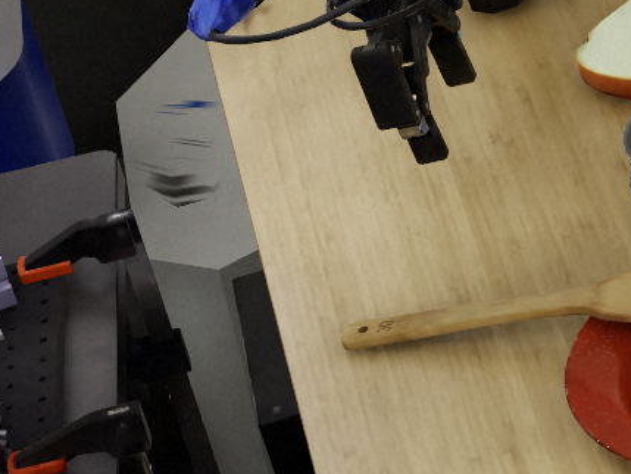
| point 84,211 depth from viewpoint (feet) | 9.8 |
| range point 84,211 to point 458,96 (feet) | 1.1 |
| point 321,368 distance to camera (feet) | 8.6 |
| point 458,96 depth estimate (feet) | 9.4 |
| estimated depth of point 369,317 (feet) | 8.8 |
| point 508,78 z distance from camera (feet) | 9.4 |
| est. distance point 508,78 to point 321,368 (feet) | 1.2 |
